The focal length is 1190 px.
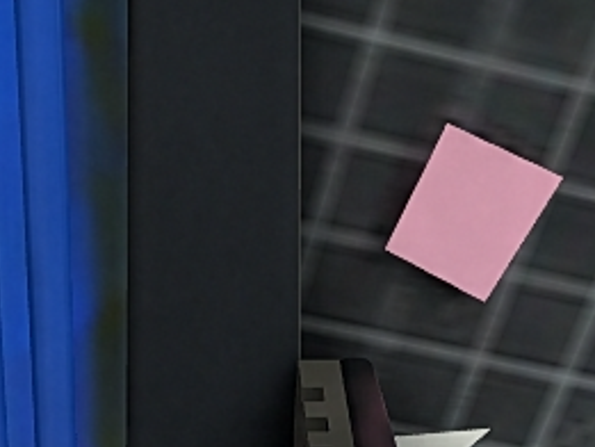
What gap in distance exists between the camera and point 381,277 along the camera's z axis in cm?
12.2

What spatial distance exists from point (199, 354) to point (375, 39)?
0.034 m

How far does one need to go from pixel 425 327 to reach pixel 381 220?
13 millimetres

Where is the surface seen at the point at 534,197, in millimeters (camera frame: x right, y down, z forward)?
(22, -2, 117)

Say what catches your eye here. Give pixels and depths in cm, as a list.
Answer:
- pink paper square (473,181): 11.5 cm

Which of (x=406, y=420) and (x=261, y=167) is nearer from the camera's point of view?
(x=261, y=167)

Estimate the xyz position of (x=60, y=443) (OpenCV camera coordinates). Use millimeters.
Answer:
(-24, 22, 117)

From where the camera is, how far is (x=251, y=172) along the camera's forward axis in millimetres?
108

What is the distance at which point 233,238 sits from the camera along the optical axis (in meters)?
0.110

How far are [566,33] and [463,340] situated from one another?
0.108 feet

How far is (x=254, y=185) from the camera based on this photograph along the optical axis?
10.9 centimetres

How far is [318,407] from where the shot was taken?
0.111 m

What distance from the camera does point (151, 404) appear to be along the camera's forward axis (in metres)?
0.115

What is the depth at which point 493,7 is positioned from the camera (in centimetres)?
11.2

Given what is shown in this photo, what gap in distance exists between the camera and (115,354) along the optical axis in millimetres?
114
